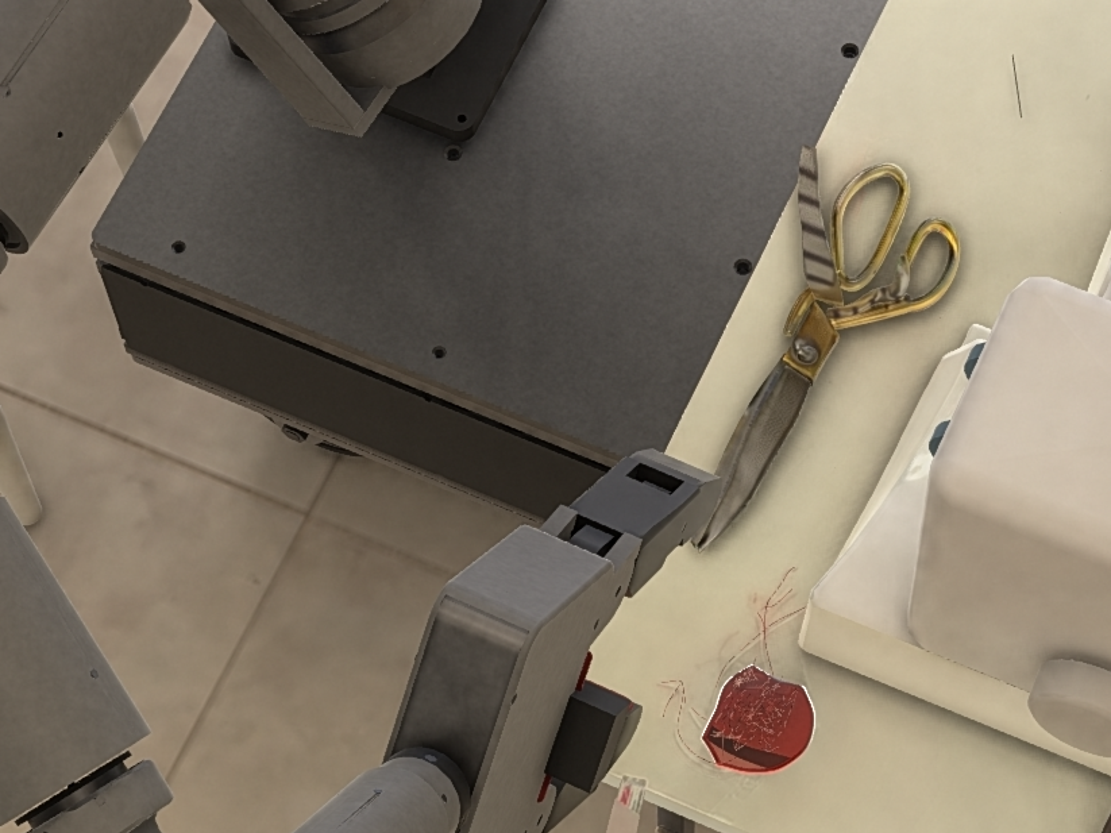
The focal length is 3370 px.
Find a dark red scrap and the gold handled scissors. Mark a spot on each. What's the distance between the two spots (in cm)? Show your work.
Dark red scrap: at (751, 724), depth ≈ 178.1 cm
Gold handled scissors: at (789, 386), depth ≈ 185.6 cm
Offset in the image plane ≈ 18.3 cm
Depth offset = 185.6 - 178.1 = 7.5 cm
Total distance = sqrt(offset in the image plane^2 + depth offset^2) = sqrt(18.3^2 + 7.5^2) = 19.8 cm
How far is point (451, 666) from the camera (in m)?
1.39
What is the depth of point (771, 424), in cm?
184.8
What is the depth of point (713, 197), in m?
2.32
